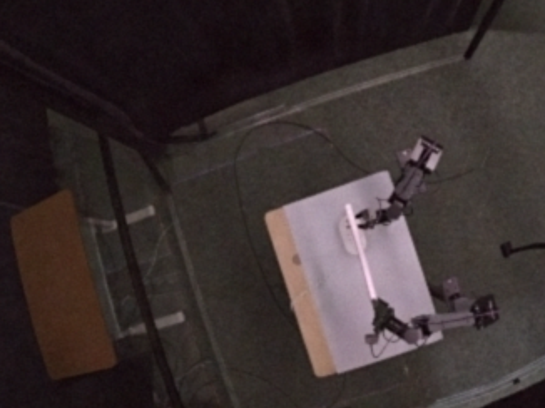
Compare the depth of point [504, 248] and the long cylindrical rod at [348, 236]. Which is farther?
=> the long cylindrical rod at [348, 236]
Compare the depth of point [330, 363] and point [402, 206]. Which is farther?
=> point [330, 363]
Give me the range from the camera to point [308, 308]. Report lengths in m.
=> 1.79 m
